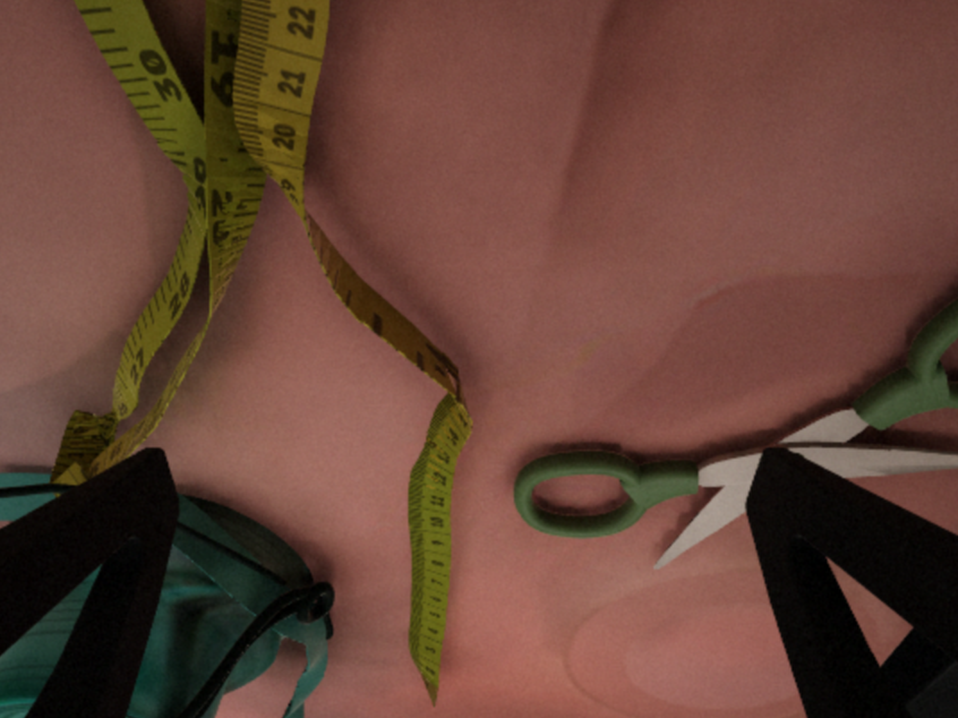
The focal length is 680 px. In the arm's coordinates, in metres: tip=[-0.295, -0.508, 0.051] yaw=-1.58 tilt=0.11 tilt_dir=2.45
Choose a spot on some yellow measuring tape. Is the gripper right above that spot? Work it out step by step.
Yellow measuring tape: pixel (285, 11)
Spot straight below the gripper: (475, 290)
Gap right in the picture ≈ -0.033 m
Gap up in the picture ≈ 0.063 m
Picture right, in the arm's axes = (cos(yaw), sin(yaw)) = (cos(-1.58), sin(-1.58)) = (-0.009, -1.000)
Picture up, in the arm's axes = (-sin(yaw), cos(yaw)) = (1.000, -0.009)
Move = gap right · picture right + gap up · picture up = -0.033 · (-0.009, -1.000) + 0.063 · (1.000, -0.009) = (0.063, 0.032) m
Goal = tip + move = (-0.295, -0.508) + (0.063, 0.032) = (-0.232, -0.476) m
Length of the move = √(0.063² + 0.032²) = 0.071 m
Lined up (within 0.02 m)? 0.071 ≥ 0.02, so no
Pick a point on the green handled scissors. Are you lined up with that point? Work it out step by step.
Green handled scissors: pixel (727, 470)
Spot straight below the gripper: (475, 290)
Gap right in the picture ≈ 0.070 m
Gap up in the picture ≈ -0.050 m
Picture right, in the arm's axes = (cos(yaw), sin(yaw)) = (cos(-1.58), sin(-1.58)) = (-0.009, -1.000)
Picture up, in the arm's axes = (-sin(yaw), cos(yaw)) = (1.000, -0.009)
Move = gap right · picture right + gap up · picture up = 0.070 · (-0.009, -1.000) + (-0.050) · (1.000, -0.009) = (-0.051, -0.070) m
Goal = tip + move = (-0.295, -0.508) + (-0.051, -0.070) = (-0.346, -0.578) m
Length of the move = √((-0.051)² + (-0.070)²) = 0.087 m
Lined up (within 0.02 m)? 0.087 ≥ 0.02, so no
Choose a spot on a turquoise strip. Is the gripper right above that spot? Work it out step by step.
Turquoise strip: pixel (314, 668)
Spot straight below the gripper: (475, 290)
Gap right in the picture ≈ -0.056 m
Gap up in the picture ≈ -0.162 m
Picture right, in the arm's axes = (cos(yaw), sin(yaw)) = (cos(-1.58), sin(-1.58)) = (-0.009, -1.000)
Picture up, in the arm's axes = (-sin(yaw), cos(yaw)) = (1.000, -0.009)
Move = gap right · picture right + gap up · picture up = -0.056 · (-0.009, -1.000) + (-0.162) · (1.000, -0.009) = (-0.161, 0.057) m
Goal = tip + move = (-0.295, -0.508) + (-0.161, 0.057) = (-0.456, -0.451) m
Length of the move = √((-0.161)² + 0.057²) = 0.171 m
Lined up (within 0.02 m)? 0.171 ≥ 0.02, so no
